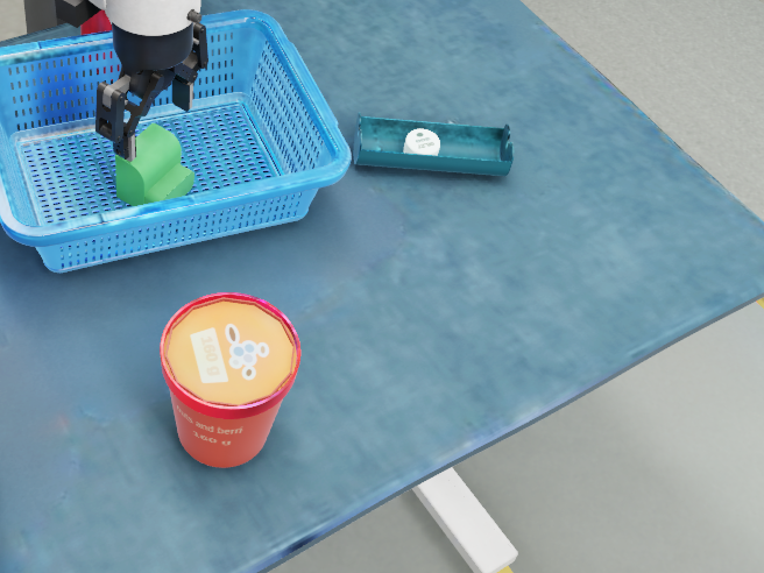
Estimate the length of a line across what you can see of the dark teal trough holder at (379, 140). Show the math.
Real span ≈ 18.1 cm
Opposite edges: (354, 138), (514, 150)
Span in the image = √((514 - 354)² + (150 - 138)²) = 160 px
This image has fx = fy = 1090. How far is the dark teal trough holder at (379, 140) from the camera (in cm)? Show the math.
Depth = focal length · real span / span in the image = 1090 · 18.1 / 160 = 123.3 cm
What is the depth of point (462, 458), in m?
1.009
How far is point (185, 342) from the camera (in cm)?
90.1
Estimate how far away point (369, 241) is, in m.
1.158
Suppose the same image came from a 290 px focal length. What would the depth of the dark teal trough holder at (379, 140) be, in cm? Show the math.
Depth = focal length · real span / span in the image = 290 · 18.1 / 160 = 32.8 cm
